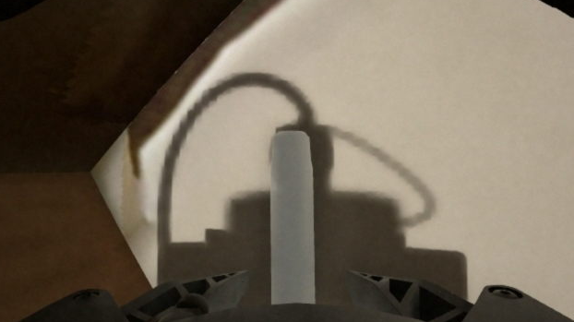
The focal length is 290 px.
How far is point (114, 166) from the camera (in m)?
0.157
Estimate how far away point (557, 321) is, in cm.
4.8
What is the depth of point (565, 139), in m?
0.127
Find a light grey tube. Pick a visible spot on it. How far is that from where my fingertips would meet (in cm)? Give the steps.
Where the fingertips would meet: pixel (298, 276), depth ≈ 11.8 cm
Light grey tube: pixel (300, 289), depth ≈ 11.3 cm
Ahead = object depth - fingertip depth = 11.3 - 11.8 = -0.5 cm
Right of the fingertips ≈ 0.1 cm
Down from the fingertips ≈ 0.3 cm
Distance = √(ahead² + right² + down²) = √((-0.5)² + 0.1² + 0.3²) = 0.6 cm
